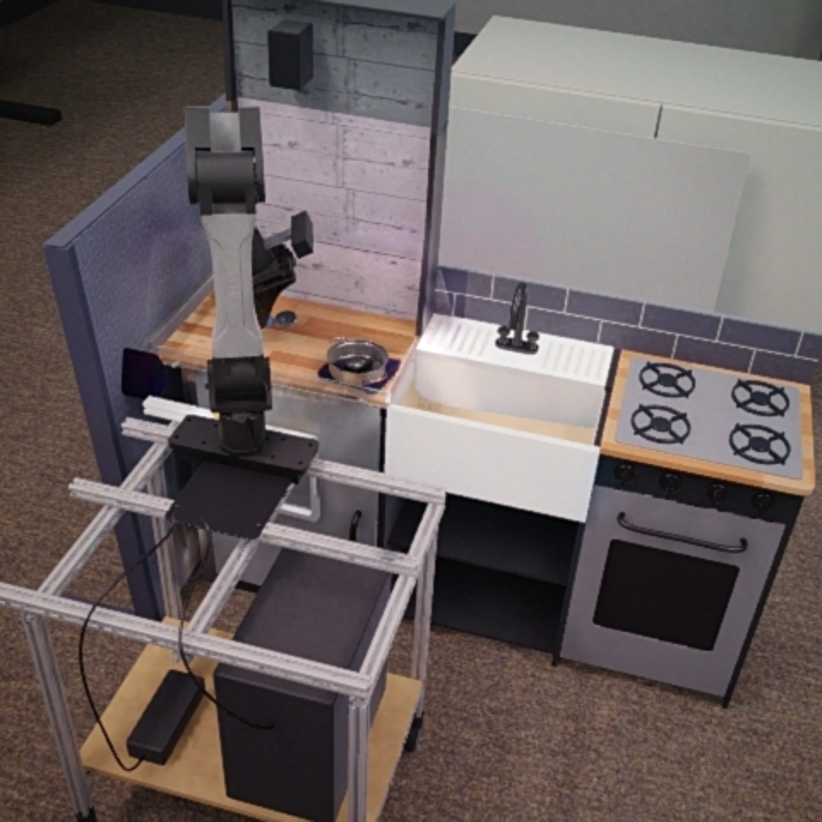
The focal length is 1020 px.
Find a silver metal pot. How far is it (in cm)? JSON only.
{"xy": [375, 350], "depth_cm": 161.6}
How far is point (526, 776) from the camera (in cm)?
163.9
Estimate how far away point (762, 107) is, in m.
2.104
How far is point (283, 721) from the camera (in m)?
1.252
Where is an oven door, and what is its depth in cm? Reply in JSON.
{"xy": [694, 613], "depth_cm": 166.5}
